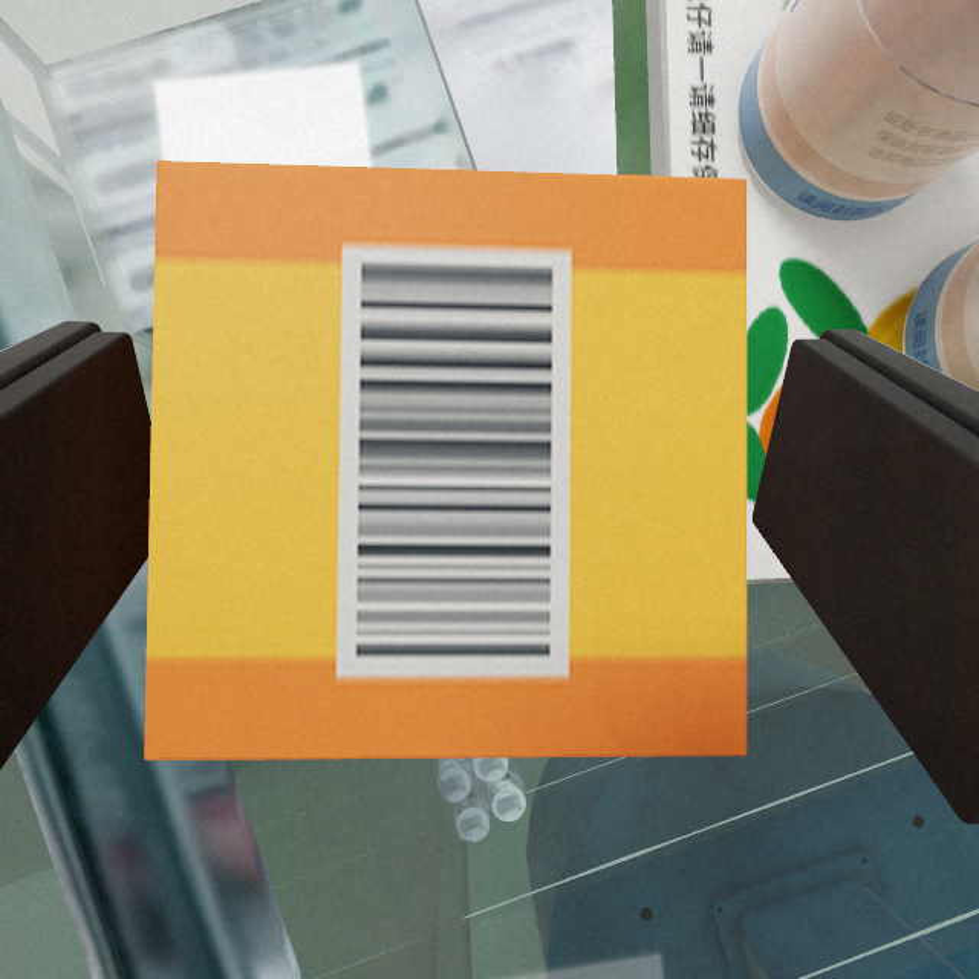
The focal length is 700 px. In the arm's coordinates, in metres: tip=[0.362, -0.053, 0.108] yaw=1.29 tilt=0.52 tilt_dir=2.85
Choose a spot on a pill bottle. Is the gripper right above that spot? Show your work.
Pill bottle: at (843, 115)
Going straight down, the gripper lands at: (461, 473)
Error right in the image ≈ 0.058 m
Error up in the image ≈ 0.052 m
Image right, in the arm's axes = (cos(yaw), sin(yaw)) = (cos(1.29), sin(1.29)) = (0.277, 0.961)
Image up, in the arm's axes = (-sin(yaw), cos(yaw)) = (-0.961, 0.277)
Move = error right · image right + error up · image up = 0.058 · (0.277, 0.961) + 0.052 · (-0.961, 0.277) = (-0.034, 0.070) m
Target = tip + move = (0.362, -0.053) + (-0.034, 0.070) = (0.328, 0.017) m
Distance to move = √((-0.034)² + 0.070²) = 0.078 m
Lined up (within 0.02 m)? 0.078 ≥ 0.02, so no
